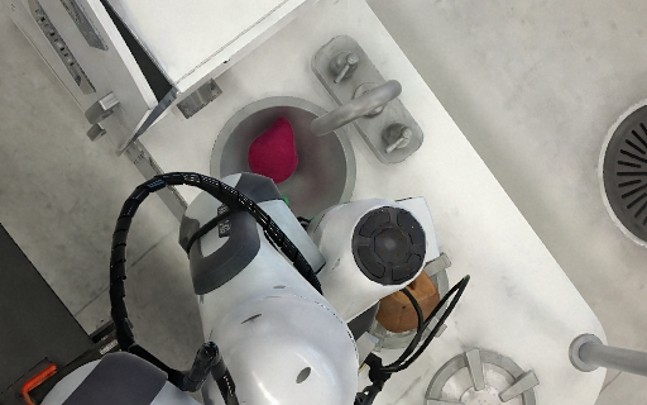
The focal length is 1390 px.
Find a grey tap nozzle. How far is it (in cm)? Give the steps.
Pixel: (367, 99)
Edges: (312, 131), (400, 84)
Size in pixels = sqrt((400 - 312)**2 + (131 - 84)**2) = 100 px
Physical size ~ 10.5 cm
Depth = focal length * physical size / size in pixels = 1390 * 10.5 / 100 = 145.9 cm
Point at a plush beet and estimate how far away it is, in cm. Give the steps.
Pixel: (278, 138)
Edges: (259, 135), (294, 170)
Size in pixels = sqrt((294 - 259)**2 + (170 - 135)**2) = 49 px
Physical size ~ 5.8 cm
Depth = focal length * physical size / size in pixels = 1390 * 5.8 / 49 = 164.5 cm
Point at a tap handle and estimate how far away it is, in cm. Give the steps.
Pixel: (339, 63)
Edges: (336, 54), (350, 74)
Size in pixels = sqrt((350 - 336)**2 + (74 - 54)**2) = 24 px
Physical size ~ 2.8 cm
Depth = focal length * physical size / size in pixels = 1390 * 2.8 / 24 = 162.2 cm
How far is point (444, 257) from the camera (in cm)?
156.2
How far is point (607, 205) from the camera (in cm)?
210.7
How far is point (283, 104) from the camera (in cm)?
155.5
